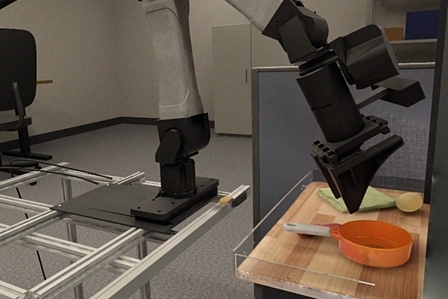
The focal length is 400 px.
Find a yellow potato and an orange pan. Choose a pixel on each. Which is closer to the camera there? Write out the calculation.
Yellow potato: pixel (405, 200), depth ~ 63.7 cm
Orange pan: pixel (379, 236), depth ~ 55.5 cm
Depths: 55.5 < 63.7
Closer to the camera: orange pan
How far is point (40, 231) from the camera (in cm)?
209.5
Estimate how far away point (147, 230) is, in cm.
64.5
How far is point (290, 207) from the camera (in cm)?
68.8
